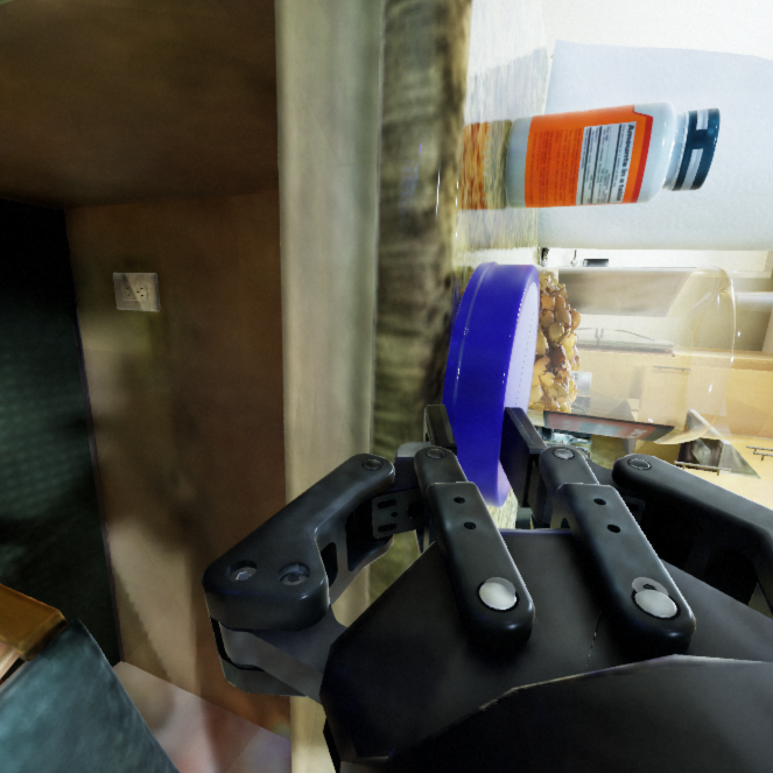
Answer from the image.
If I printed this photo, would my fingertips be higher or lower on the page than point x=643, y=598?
higher
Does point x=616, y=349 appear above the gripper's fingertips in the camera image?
yes
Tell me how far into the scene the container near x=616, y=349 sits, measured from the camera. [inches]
12 in
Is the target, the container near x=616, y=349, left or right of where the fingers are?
right
